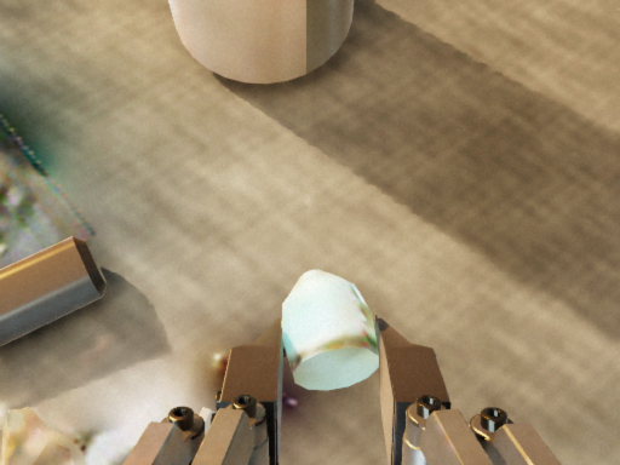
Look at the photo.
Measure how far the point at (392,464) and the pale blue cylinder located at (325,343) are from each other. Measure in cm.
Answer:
3.8 centimetres
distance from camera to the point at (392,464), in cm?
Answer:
15.8 centimetres
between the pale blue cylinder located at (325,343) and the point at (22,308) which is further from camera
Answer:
The point at (22,308)
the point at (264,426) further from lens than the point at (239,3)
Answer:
No
